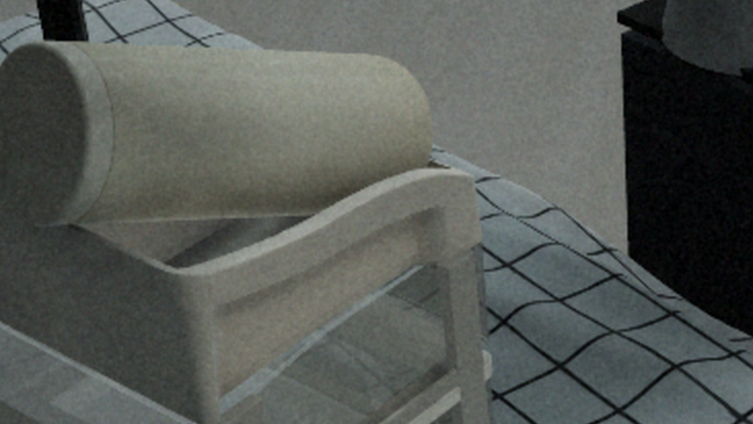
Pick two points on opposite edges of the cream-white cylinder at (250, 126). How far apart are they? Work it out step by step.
Real size ≈ 6.2 cm
Opposite edges: (250, 49), (252, 218)
Apparent size = √((252 - 250)² + (218 - 49)²) = 169 px
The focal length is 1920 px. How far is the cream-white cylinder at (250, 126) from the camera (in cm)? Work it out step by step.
Distance from the camera = focal length · real size / apparent size = 1920 · 6.2 / 169 = 70.4 cm
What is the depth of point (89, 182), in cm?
63.2
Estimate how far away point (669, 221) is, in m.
1.350
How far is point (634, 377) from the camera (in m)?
0.965
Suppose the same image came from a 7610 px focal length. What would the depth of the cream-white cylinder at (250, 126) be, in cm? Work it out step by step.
Distance from the camera = focal length · real size / apparent size = 7610 · 6.2 / 169 = 279.2 cm
